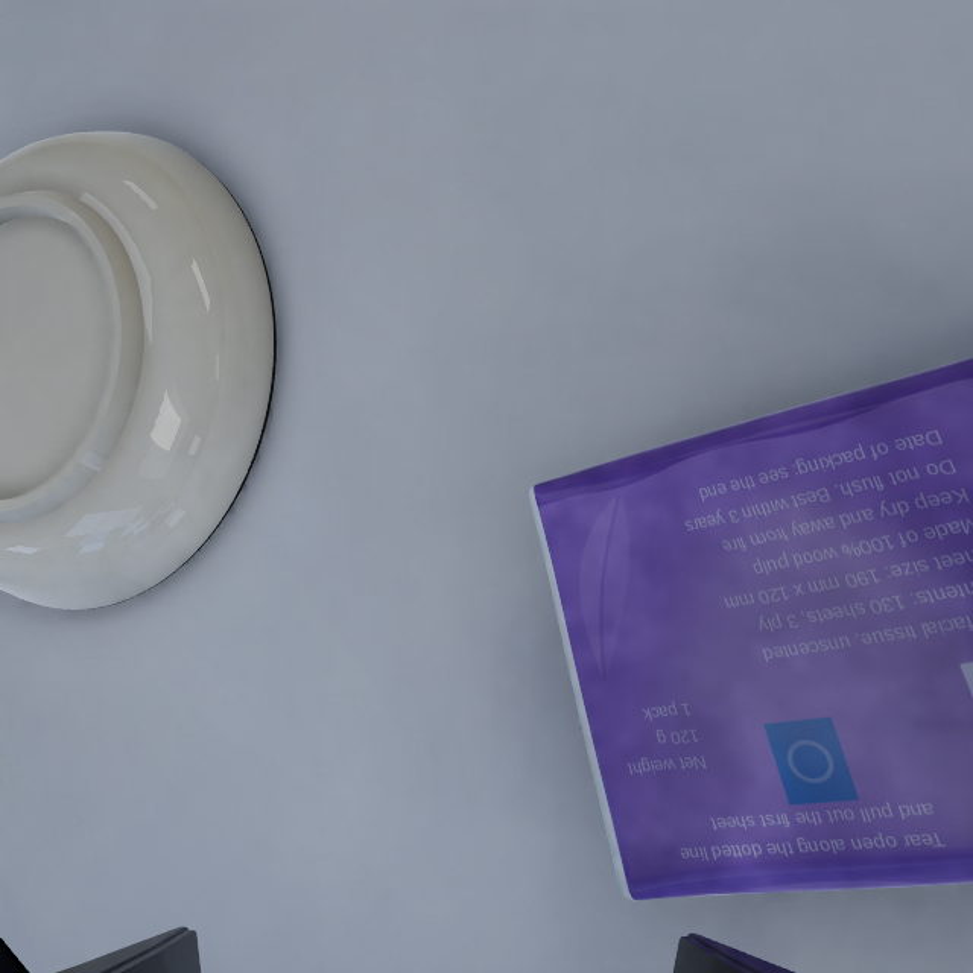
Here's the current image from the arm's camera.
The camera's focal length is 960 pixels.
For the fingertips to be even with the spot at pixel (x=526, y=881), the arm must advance 9.8 cm.
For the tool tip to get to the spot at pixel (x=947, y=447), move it 9.6 cm right, 6.0 cm up and 5.9 cm forward.
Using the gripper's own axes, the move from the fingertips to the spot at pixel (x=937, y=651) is 9.2 cm right, 2.7 cm up and 4.1 cm forward.
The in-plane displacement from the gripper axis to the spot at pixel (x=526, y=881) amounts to 2.2 cm right and 9.2 cm down.
